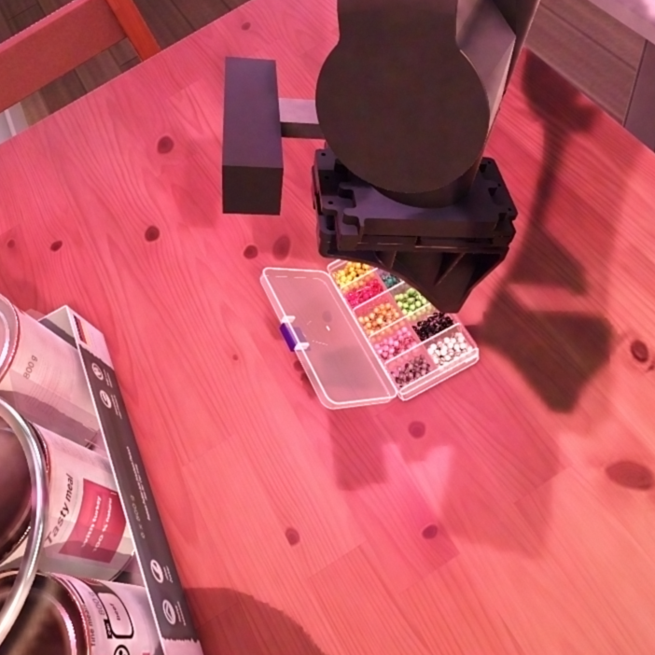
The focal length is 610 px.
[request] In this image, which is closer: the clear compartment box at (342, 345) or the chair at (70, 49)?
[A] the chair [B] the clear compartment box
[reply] [B]
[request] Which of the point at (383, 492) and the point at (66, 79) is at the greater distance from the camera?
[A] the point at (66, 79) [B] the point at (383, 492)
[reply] [A]
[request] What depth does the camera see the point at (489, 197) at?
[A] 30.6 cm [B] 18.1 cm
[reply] [A]
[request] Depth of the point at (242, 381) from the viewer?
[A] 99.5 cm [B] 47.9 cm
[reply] [B]
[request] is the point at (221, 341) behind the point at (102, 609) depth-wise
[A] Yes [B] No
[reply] [A]
